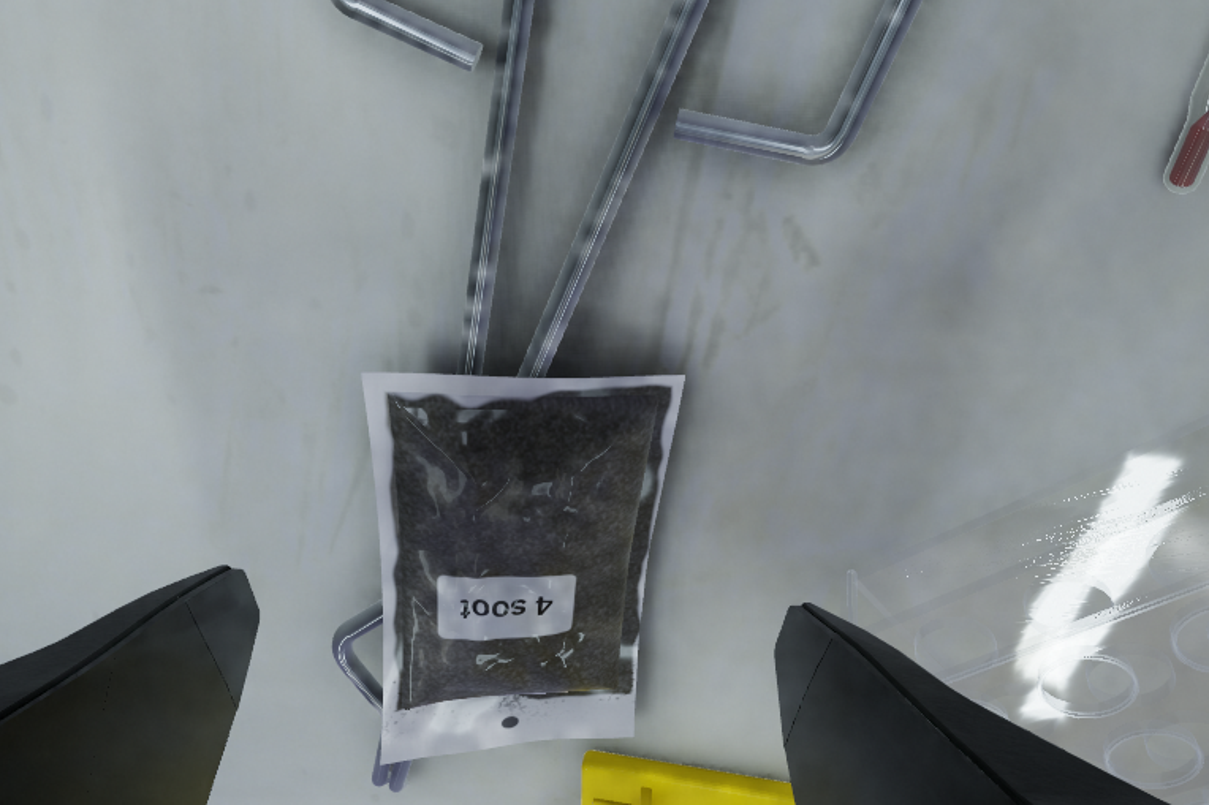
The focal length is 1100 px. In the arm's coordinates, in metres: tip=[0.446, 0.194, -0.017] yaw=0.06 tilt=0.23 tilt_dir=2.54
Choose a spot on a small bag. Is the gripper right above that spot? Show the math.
Small bag: pixel (500, 536)
Spot straight below the gripper: (581, 389)
Gap right in the image ≈ -0.012 m
Gap up in the image ≈ -0.028 m
Image right, in the arm's axes = (cos(yaw), sin(yaw)) = (cos(0.06), sin(0.06)) = (0.998, 0.060)
Image up, in the arm's axes = (-sin(yaw), cos(yaw)) = (-0.060, 0.998)
Move = gap right × image right + gap up × image up = -0.012 × (0.998, 0.060) + (-0.028) × (-0.060, 0.998) = (-0.010, -0.029) m
Goal = tip + move = (0.446, 0.194) + (-0.010, -0.029) = (0.436, 0.165) m
Distance to move = √((-0.010)² + (-0.029)²) = 0.031 m
Lined up (within 0.02 m)? 0.031 ≥ 0.02, so no
